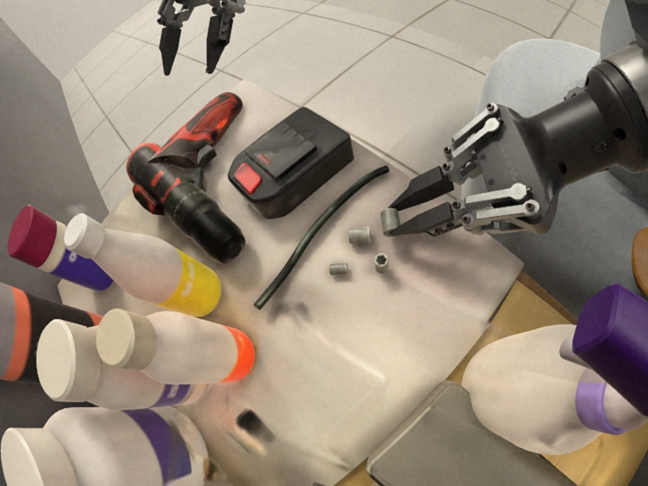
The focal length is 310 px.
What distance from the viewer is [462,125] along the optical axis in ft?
2.116

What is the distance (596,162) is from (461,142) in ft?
0.315

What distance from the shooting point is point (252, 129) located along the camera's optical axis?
0.349 meters

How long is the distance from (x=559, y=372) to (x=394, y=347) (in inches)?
5.70

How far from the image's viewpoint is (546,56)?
36.8 centimetres

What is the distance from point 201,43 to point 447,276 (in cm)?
135.0

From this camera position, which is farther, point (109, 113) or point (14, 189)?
point (109, 113)

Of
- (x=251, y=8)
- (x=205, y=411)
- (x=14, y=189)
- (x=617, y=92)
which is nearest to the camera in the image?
(x=617, y=92)

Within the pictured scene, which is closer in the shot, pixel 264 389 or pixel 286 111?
pixel 264 389

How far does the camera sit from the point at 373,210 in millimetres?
279

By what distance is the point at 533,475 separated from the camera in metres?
0.142

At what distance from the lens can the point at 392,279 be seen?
9.93 inches

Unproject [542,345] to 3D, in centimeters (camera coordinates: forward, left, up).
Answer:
(11.5, -10.2, -4.8)

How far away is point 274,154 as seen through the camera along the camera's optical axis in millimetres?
273

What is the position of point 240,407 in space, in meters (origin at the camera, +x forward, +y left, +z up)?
(0.236, 0.071, -0.142)

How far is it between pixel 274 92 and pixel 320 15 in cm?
46.5

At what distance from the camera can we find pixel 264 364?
0.247 m
